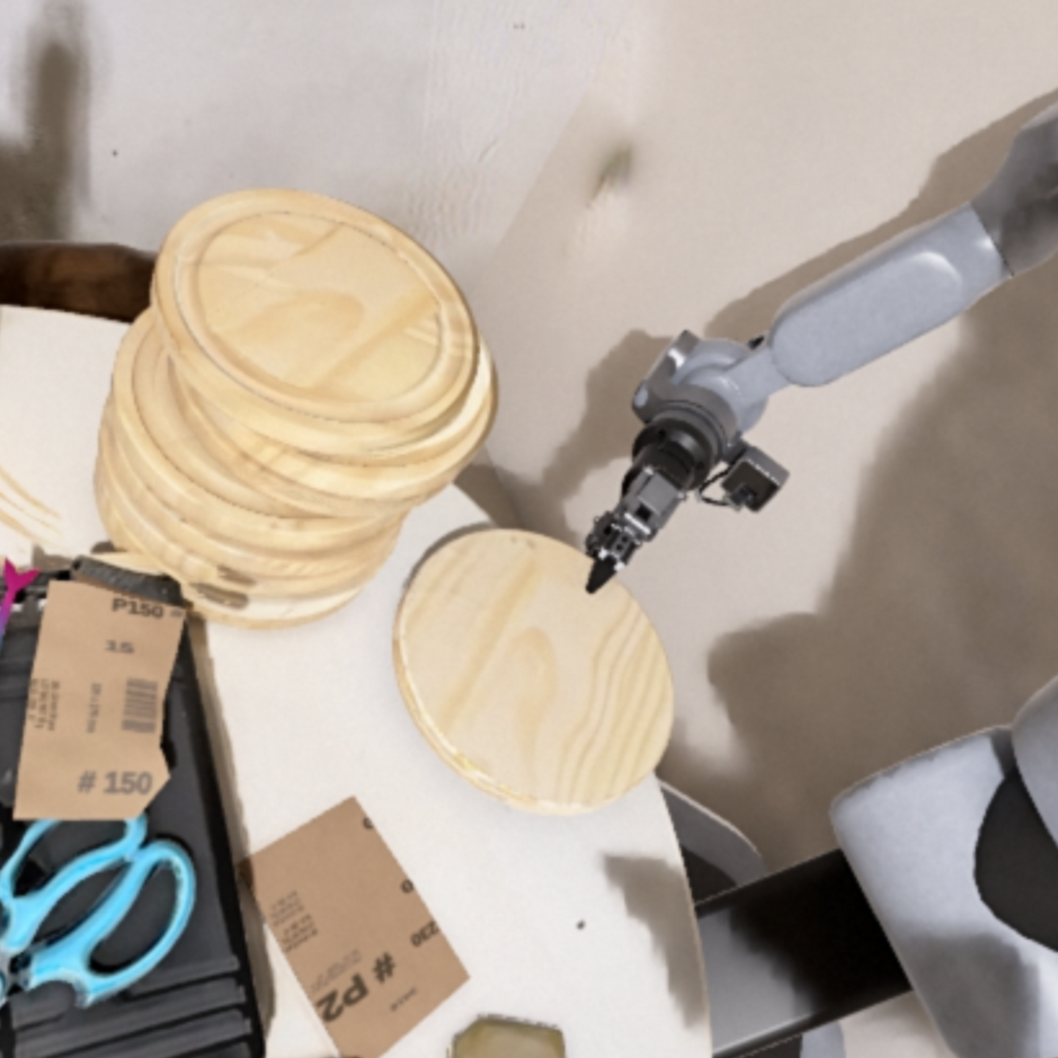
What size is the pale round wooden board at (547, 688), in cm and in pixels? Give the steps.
Actual span ≈ 20.1 cm
Opposite edges: (423, 564), (640, 781)
Span in pixels = √((640 - 423)² + (781 - 564)²) = 307 px
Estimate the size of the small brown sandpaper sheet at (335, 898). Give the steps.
Actual span ≈ 12.8 cm
Opposite edges: (294, 828), (412, 1028)
Span in pixels = √((412 - 294)² + (1028 - 828)²) = 232 px
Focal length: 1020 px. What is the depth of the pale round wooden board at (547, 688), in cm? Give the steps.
Depth = focal length × actual span / span in pixels = 1020 × 20.1 / 307 = 66.8 cm
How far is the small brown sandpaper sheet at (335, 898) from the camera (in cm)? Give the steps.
Depth = focal length × actual span / span in pixels = 1020 × 12.8 / 232 = 56.3 cm
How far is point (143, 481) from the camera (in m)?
0.596
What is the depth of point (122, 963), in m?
0.489
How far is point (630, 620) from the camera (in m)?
0.739
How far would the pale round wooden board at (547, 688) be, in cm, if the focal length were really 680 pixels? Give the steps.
Depth = focal length × actual span / span in pixels = 680 × 20.1 / 307 = 44.5 cm
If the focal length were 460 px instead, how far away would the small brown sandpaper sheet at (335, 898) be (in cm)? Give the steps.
Depth = focal length × actual span / span in pixels = 460 × 12.8 / 232 = 25.4 cm
